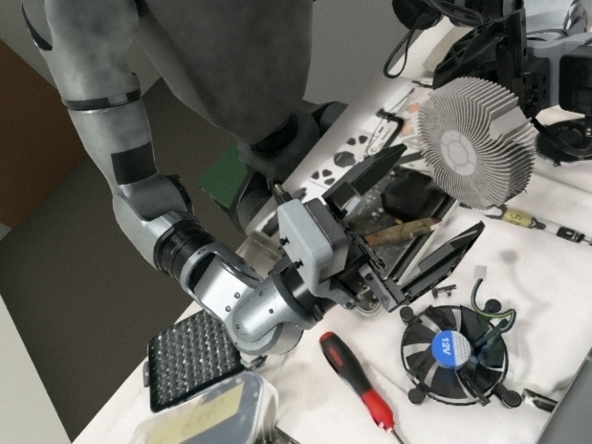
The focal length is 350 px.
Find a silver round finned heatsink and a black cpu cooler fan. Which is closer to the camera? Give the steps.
Silver round finned heatsink: pixel (479, 155), depth ≈ 22.4 cm
Black cpu cooler fan: pixel (469, 372), depth ≈ 32.6 cm
Comparison: 22.4 < 32.6
Closer: silver round finned heatsink
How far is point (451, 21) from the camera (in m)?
0.393
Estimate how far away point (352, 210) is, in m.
0.481
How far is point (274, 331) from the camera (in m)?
0.281
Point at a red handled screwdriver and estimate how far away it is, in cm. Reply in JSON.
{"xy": [345, 359], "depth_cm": 38.3}
